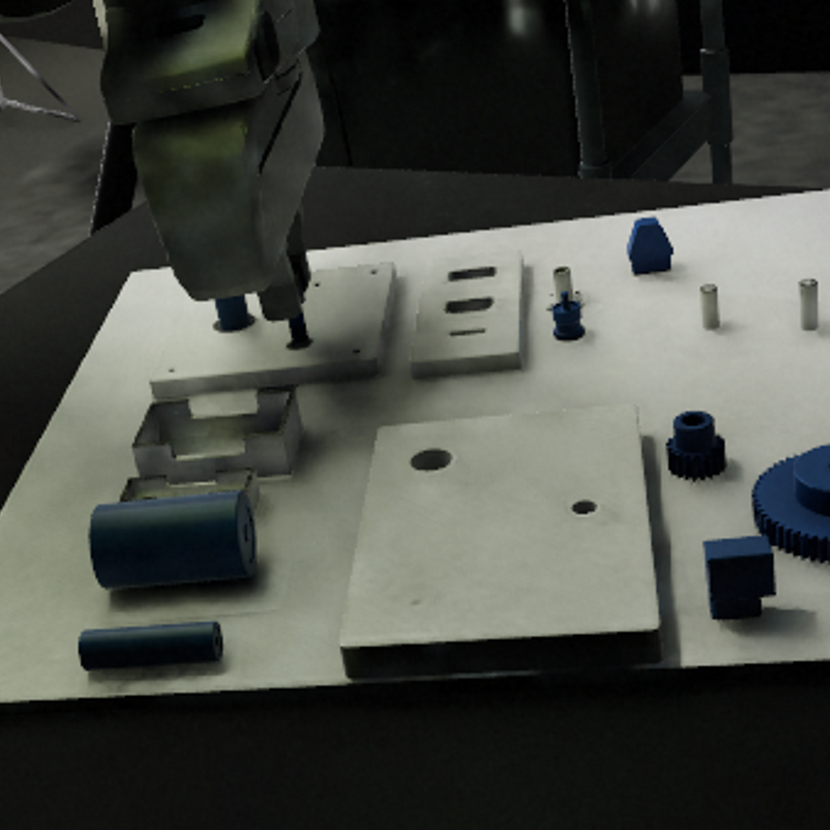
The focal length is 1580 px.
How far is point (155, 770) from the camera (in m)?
0.526
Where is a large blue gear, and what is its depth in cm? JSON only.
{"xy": [816, 495], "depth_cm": 54.9}
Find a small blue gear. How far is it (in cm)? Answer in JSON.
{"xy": [701, 456], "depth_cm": 59.8}
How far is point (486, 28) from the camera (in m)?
1.715
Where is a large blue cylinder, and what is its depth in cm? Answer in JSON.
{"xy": [206, 532], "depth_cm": 58.9}
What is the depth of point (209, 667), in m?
0.560
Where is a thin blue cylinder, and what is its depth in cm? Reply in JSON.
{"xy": [143, 647], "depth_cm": 55.9}
